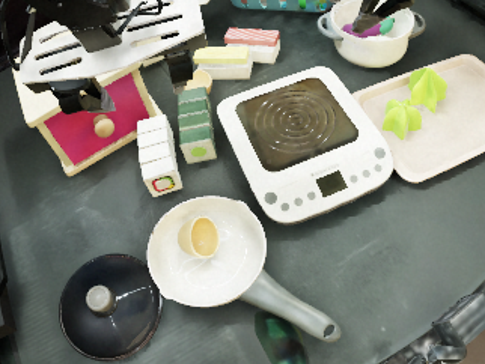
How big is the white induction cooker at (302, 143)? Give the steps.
Actual span ≈ 15.5 cm
Opposite edges: (242, 171), (367, 115)
Span in the image = sqrt((367 - 242)^2 + (171 - 115)^2) = 137 px
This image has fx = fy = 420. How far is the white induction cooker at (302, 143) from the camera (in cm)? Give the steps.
Depth = focal length * actual span / span in the image = 420 * 15.5 / 137 = 47.5 cm
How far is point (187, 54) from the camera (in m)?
0.322
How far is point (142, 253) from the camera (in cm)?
43.5
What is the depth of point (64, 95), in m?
0.326
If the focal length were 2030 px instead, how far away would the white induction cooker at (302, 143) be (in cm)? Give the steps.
Depth = focal length * actual span / span in the image = 2030 * 15.5 / 137 = 229.7 cm
